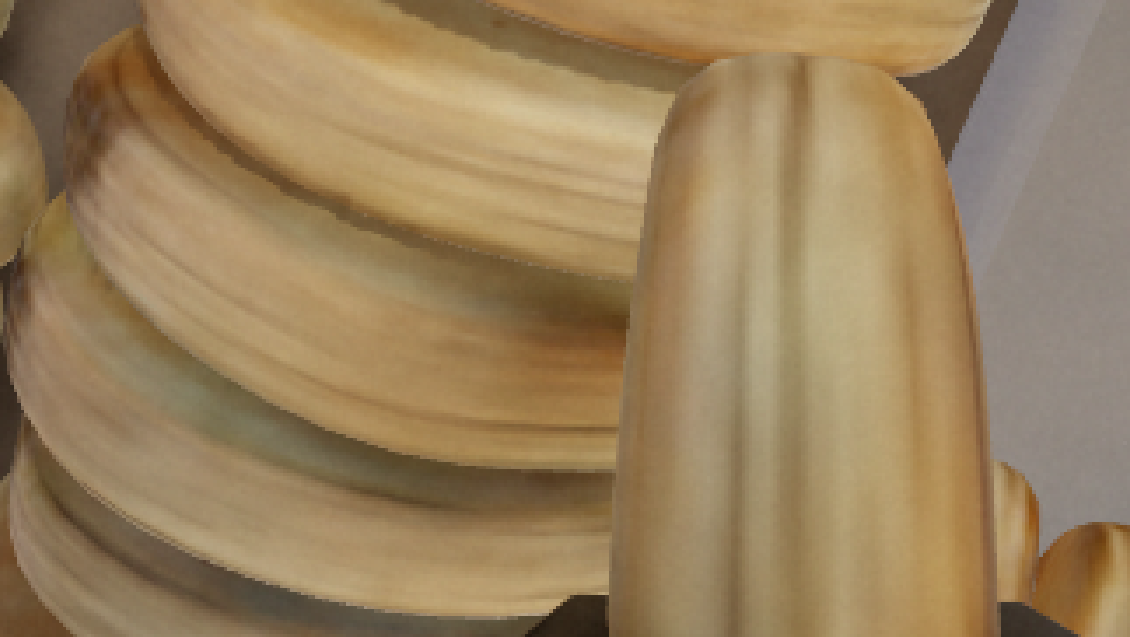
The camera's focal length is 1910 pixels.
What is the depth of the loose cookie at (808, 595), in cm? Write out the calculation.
Physical size ≈ 2.0 cm
Edge pixels: (609, 594), (996, 596)
Size in the image = √((996 − 609)² + (596 − 594)²) = 387 px
Depth = focal length × physical size ÷ size in the image = 1910 × 2.0 ÷ 387 = 9.9 cm
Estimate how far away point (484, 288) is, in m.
0.208
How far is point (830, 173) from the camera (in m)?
0.109
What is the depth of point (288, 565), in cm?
21.6
